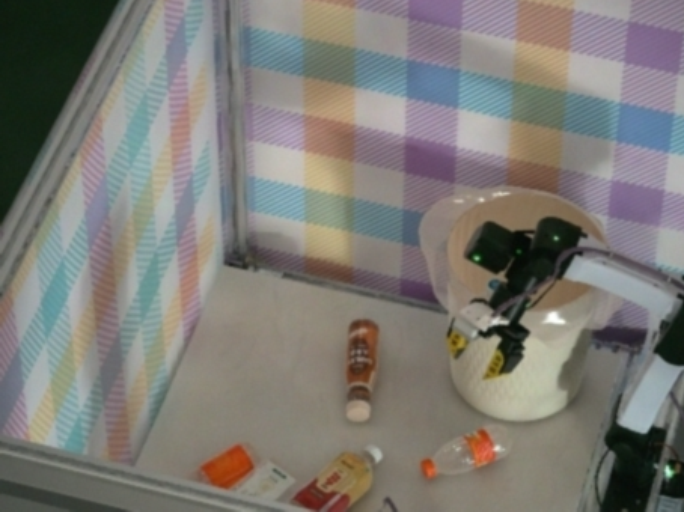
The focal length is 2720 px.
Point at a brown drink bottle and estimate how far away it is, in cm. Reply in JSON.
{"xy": [359, 383], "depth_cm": 451.5}
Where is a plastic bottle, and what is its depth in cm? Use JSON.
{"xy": [332, 497], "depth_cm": 432.7}
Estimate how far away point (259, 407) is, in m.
4.53
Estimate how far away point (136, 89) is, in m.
4.00
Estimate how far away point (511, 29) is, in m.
4.26
